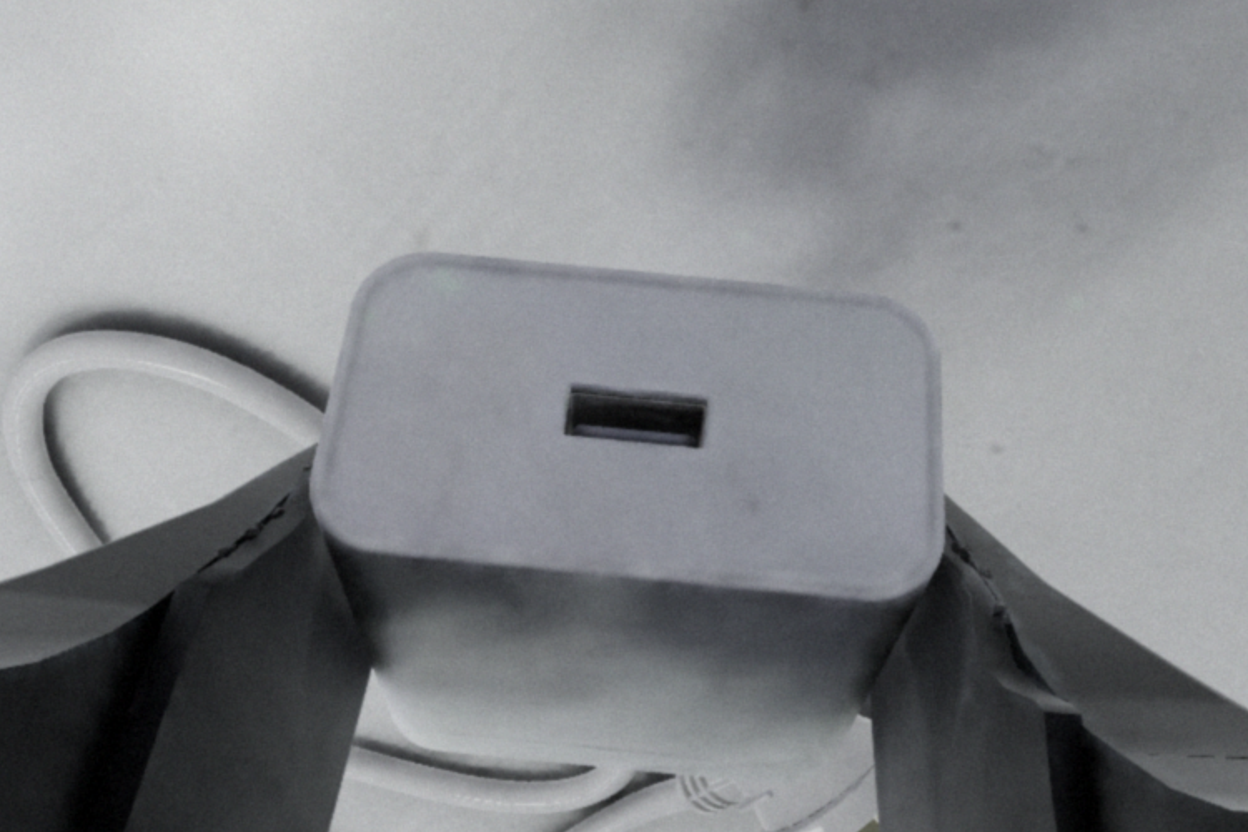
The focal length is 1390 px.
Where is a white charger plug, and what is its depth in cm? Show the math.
Location: (774, 539)
Opposite edges: (309, 489), (943, 550)
Span in pixels = √((943 - 309)² + (550 - 489)²) = 637 px
True span ≈ 5.4 cm
Distance from the camera = focal length · true span / span in pixels = 1390 · 5.4 / 637 = 11.8 cm
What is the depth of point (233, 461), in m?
0.263
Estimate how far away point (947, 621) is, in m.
0.117
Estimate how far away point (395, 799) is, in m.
0.319
